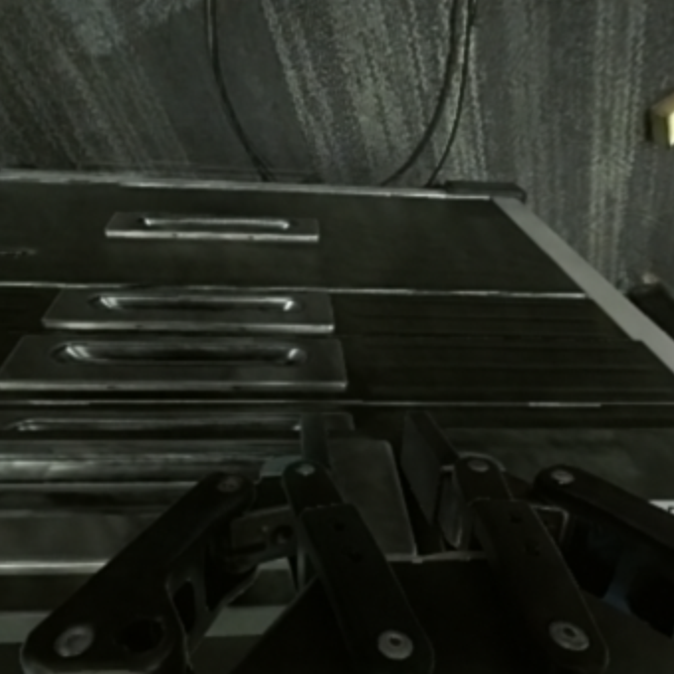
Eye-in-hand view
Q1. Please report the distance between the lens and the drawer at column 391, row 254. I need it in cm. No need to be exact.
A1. Looks like 48cm.

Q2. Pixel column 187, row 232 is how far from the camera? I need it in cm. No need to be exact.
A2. About 48cm.

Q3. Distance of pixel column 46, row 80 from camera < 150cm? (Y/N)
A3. Y.

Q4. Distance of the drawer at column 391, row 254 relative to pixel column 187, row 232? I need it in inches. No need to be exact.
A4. Roughly 8in.

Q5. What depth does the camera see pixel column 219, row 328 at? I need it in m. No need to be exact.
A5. Its depth is about 0.34m.

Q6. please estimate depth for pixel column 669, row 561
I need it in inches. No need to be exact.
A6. Roughly 4in.

